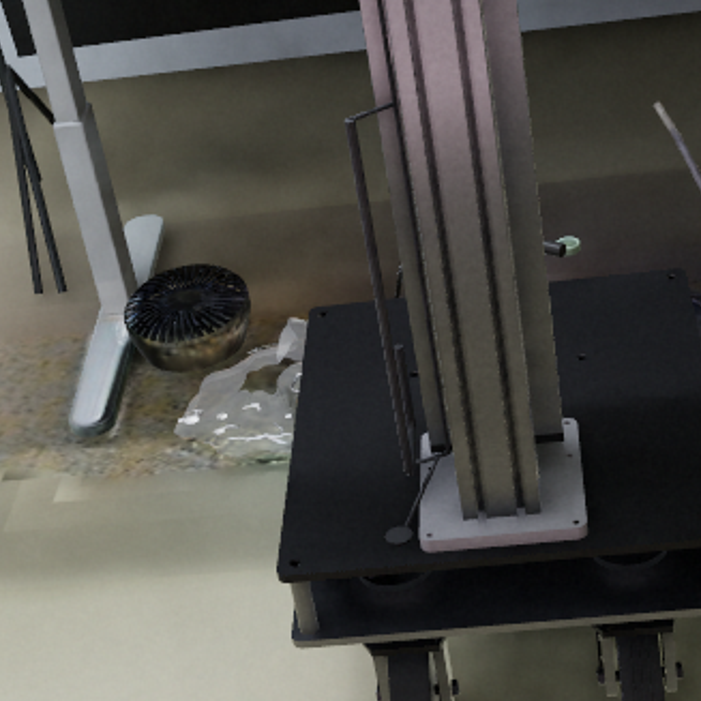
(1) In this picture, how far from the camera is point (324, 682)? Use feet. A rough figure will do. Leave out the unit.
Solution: 7
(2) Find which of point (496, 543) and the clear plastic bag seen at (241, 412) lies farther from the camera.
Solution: clear plastic bag seen at (241, 412)
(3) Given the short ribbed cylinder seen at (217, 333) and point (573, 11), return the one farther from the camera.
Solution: point (573, 11)
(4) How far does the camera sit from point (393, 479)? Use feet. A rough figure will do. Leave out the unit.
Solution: 6
